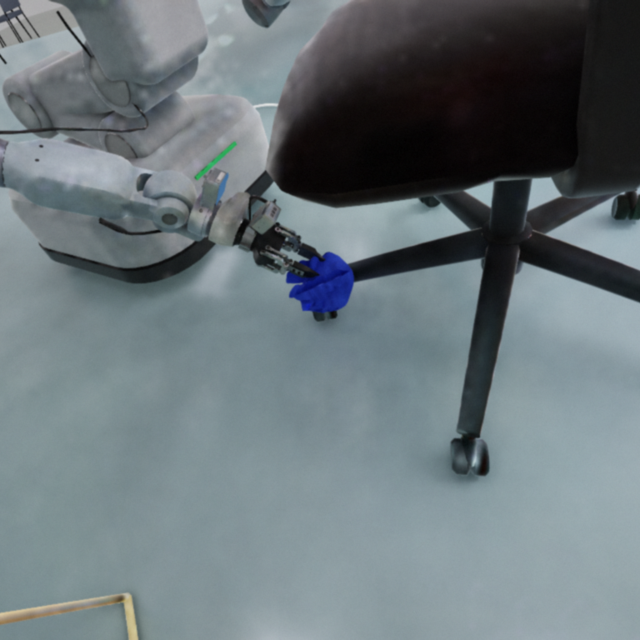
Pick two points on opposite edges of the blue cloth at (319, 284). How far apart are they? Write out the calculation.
Actual size ~ 12.1 cm
Edge pixels: (289, 294), (353, 274)
Size in the image = sqrt((353 - 289)**2 + (294 - 274)**2) = 67 px
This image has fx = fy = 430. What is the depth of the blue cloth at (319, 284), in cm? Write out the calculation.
Distance = focal length * actual size / size in the image = 430 * 12.1 / 67 = 77.7 cm
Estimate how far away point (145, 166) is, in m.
0.960
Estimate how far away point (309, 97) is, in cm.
43.1
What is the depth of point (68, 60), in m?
0.931
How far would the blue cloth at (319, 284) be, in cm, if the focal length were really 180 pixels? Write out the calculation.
Distance = focal length * actual size / size in the image = 180 * 12.1 / 67 = 32.5 cm
